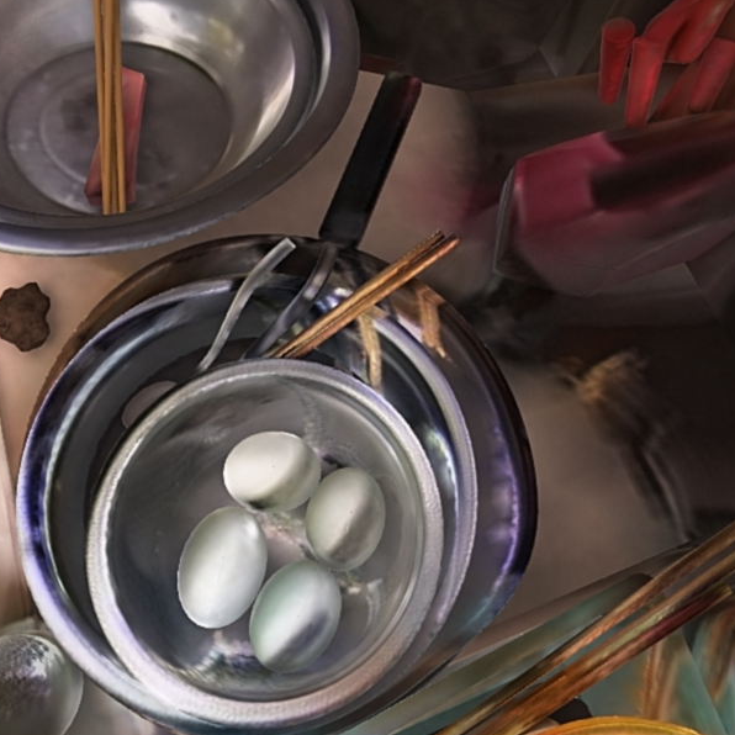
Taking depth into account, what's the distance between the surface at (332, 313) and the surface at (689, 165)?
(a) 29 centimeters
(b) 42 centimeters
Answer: (a)
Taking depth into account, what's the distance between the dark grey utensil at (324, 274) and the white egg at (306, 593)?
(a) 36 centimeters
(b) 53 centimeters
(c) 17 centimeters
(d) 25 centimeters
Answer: (c)
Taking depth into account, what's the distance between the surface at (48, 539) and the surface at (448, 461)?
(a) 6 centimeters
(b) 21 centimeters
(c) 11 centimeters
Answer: (b)
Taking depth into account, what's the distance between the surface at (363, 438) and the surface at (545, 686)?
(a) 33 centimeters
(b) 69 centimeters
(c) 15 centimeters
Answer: (c)
